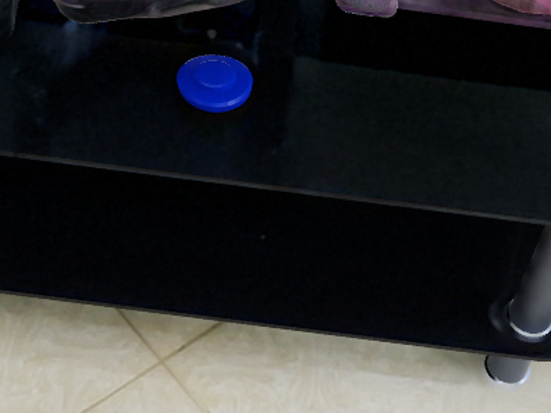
* **far object the blue bottle cap at <230, 79> vs the spot at <2, 225>:** the spot at <2, 225>
* **the spot at <420, 273> distance from lens:** 1033mm
* **farther from camera (the spot at <249, 166> vs the spot at <419, 264>):** the spot at <419, 264>
* **farther from lens, the spot at <53, 365> or the spot at <345, 124>:** the spot at <53, 365>
